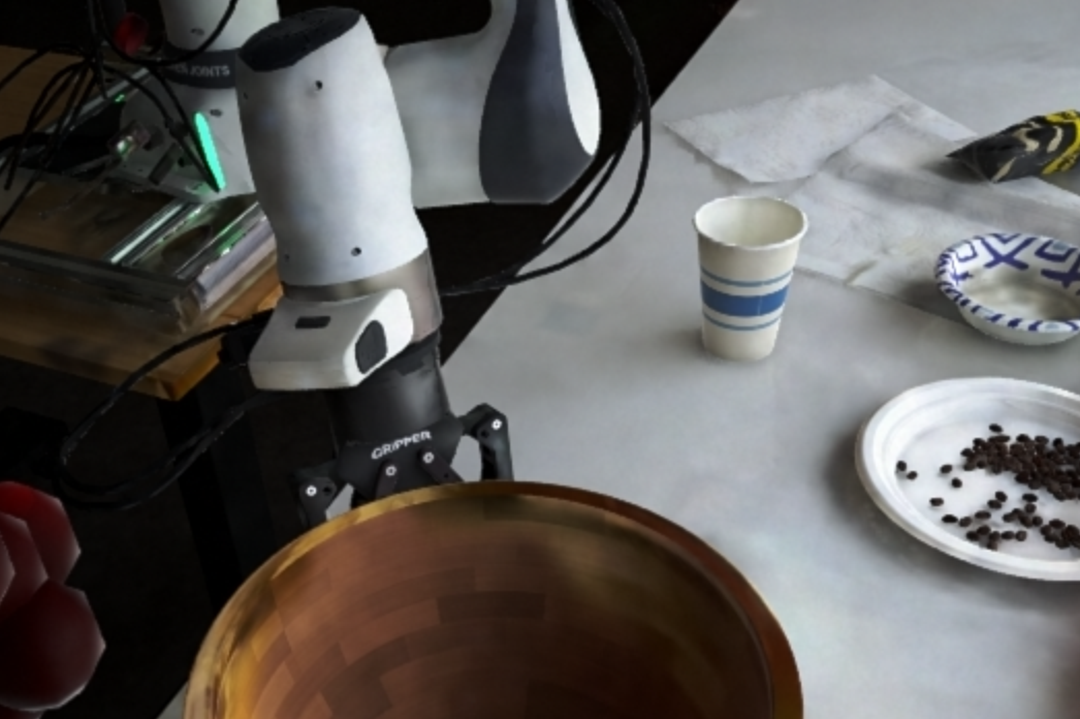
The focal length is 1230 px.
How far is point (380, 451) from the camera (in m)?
0.749
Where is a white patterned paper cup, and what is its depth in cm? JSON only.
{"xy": [738, 325], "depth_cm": 100.5}
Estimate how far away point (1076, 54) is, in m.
1.463
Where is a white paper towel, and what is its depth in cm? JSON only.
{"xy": [777, 153], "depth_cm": 131.5}
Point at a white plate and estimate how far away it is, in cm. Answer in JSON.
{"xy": [940, 416], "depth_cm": 94.6}
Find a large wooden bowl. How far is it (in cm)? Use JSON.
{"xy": [428, 579], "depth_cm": 72.4}
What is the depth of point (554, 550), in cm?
71.1
